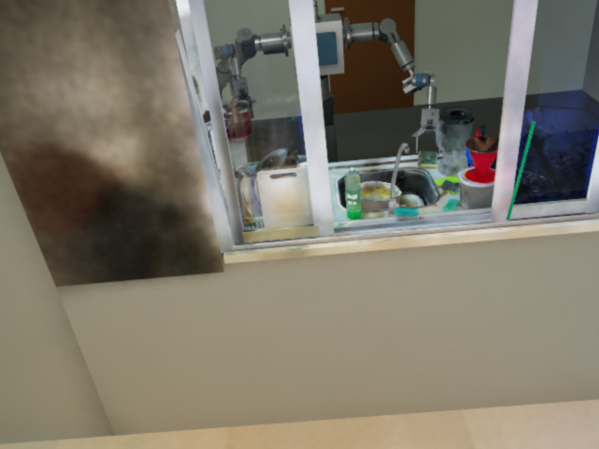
Of the blender jug at (457, 140) and the spot at (322, 48), the one in front from the camera's view is the blender jug at (457, 140).
Looking through the camera, the red coffee dripper at (480, 167) is about 223 centimeters away.
Seen from the camera, the spot at (474, 157) lies at a depth of 221 centimeters.
The actual distance between the blender jug at (457, 140) and the red coffee dripper at (480, 167) is close to 30 centimeters.
Of the green detergent bottle at (354, 184) and the spot at (405, 172), the one sitting further away is the spot at (405, 172).
In camera coordinates, the spot at (425, 170) has a depth of 265 centimeters.
The estimated depth of the spot at (482, 164) from the camera is 221 centimeters.
